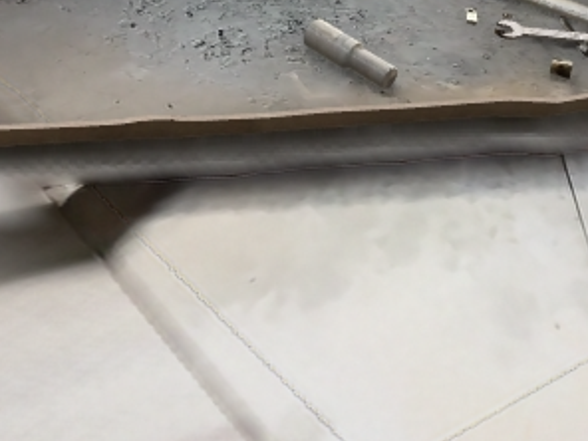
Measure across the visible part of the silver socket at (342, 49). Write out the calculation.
True span ≈ 7.9 cm
Endpoints: (306, 28), (394, 81)
Apparent span = √((394 − 306)² + (81 − 28)²) = 103 px
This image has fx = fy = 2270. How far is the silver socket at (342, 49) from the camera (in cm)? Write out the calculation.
Depth = focal length × true span ÷ apparent span = 2270 × 7.9 ÷ 103 = 174.1 cm
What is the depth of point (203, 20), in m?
1.676
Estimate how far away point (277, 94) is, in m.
1.614
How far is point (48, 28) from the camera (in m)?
1.620
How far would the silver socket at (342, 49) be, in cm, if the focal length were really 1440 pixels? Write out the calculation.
Depth = focal length × true span ÷ apparent span = 1440 × 7.9 ÷ 103 = 110.4 cm
